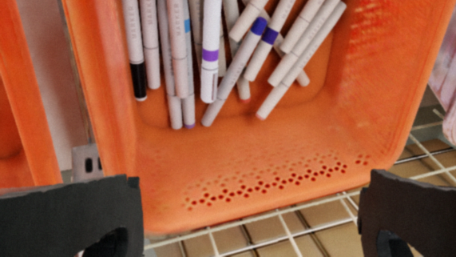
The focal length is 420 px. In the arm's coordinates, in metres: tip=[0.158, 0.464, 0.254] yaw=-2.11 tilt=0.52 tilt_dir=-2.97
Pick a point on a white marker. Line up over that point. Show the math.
White marker: pixel (208, 51)
Where the gripper would land: above the image
Gap right in the image: about 0.048 m
Gap up in the image: about -0.097 m
Image right, in the arm's axes = (cos(yaw), sin(yaw)) = (cos(-2.11), sin(-2.11)) = (-0.513, -0.858)
Image up, in the arm's axes = (-sin(yaw), cos(yaw)) = (0.858, -0.513)
Move = gap right * image right + gap up * image up = 0.048 * (-0.513, -0.858) + (-0.097) * (0.858, -0.513) = (-0.108, 0.009) m
New position = tip + move = (0.158, 0.464) + (-0.108, 0.009) = (0.050, 0.473) m
Distance to move = sqrt((-0.108)^2 + 0.009^2) = 0.108 m
Lined up to begin with (within 0.02 m)? 0.108 >= 0.02, so no
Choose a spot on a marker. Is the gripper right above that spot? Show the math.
Marker: pixel (136, 42)
Where the gripper would land: above the image
Gap right in the image: about -0.006 m
Gap up in the image: about -0.085 m
Image right, in the arm's axes = (cos(yaw), sin(yaw)) = (cos(-2.11), sin(-2.11)) = (-0.513, -0.858)
Image up, in the arm's axes = (-sin(yaw), cos(yaw)) = (0.858, -0.513)
Move = gap right * image right + gap up * image up = -0.006 * (-0.513, -0.858) + (-0.085) * (0.858, -0.513) = (-0.070, 0.049) m
New position = tip + move = (0.158, 0.464) + (-0.070, 0.049) = (0.088, 0.513) m
Distance to move = sqrt((-0.070)^2 + 0.049^2) = 0.085 m
Lined up (within 0.02 m)? 0.085 >= 0.02, so no
